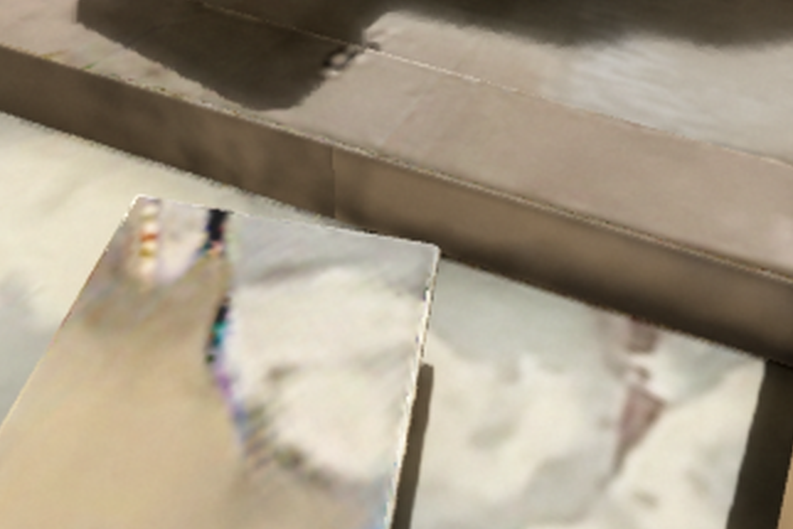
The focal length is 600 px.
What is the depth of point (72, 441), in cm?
7.5
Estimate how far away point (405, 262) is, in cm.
9.4
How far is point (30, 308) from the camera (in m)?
0.131
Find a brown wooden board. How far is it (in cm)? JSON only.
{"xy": [217, 84], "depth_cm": 13.5}
